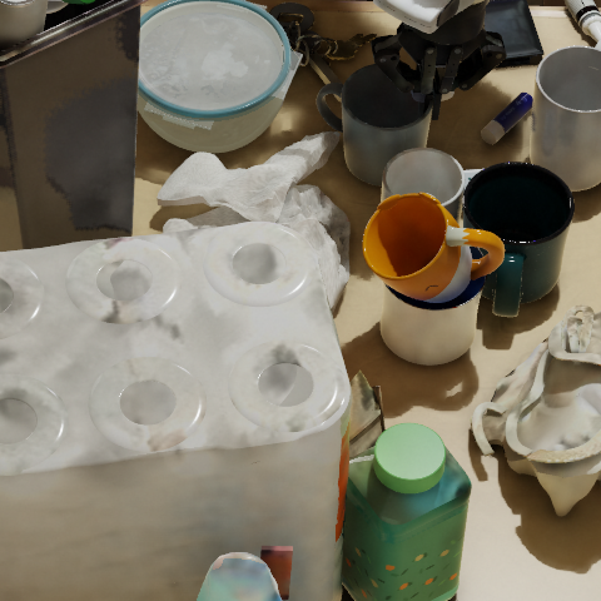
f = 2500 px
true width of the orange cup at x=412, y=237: 0.11 m
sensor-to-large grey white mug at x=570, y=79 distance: 2.44 m
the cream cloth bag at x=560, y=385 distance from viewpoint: 2.21 m
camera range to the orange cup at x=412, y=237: 2.28 m
